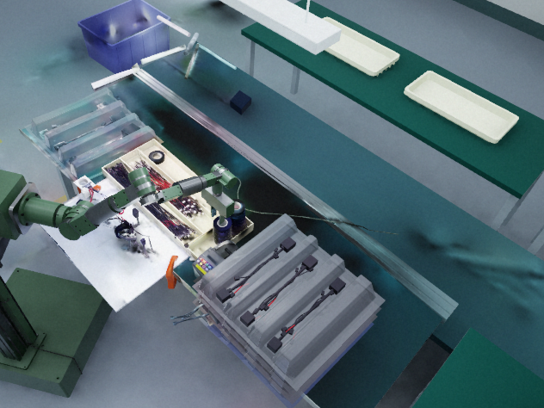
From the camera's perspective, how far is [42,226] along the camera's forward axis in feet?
7.094

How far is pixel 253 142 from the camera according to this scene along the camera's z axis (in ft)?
9.440

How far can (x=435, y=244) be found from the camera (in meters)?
2.502

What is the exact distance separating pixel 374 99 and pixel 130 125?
4.514 ft

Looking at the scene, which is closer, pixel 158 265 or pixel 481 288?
pixel 158 265

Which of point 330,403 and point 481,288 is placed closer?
point 330,403

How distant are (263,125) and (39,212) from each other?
1477mm

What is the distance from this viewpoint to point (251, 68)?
139.49 inches

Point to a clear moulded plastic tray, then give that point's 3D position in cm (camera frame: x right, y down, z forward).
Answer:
[80, 148], at (-91.3, -26.5, 240.9)

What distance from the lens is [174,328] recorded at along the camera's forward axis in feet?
9.117

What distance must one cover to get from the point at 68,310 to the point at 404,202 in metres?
1.809

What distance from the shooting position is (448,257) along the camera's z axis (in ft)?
8.049

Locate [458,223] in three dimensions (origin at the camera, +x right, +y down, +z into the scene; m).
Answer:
(0.957, 0.099, 2.601)

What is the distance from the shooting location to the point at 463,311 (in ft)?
7.438

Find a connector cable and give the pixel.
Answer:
(273, 345)

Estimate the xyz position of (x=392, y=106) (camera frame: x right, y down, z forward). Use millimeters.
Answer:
(693, -560, 2902)

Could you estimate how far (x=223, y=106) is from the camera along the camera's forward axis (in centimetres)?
306.4

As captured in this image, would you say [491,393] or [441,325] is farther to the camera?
[441,325]

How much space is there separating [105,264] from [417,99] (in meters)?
1.931

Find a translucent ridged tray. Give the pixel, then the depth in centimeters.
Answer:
(347, 306), 173.6 centimeters
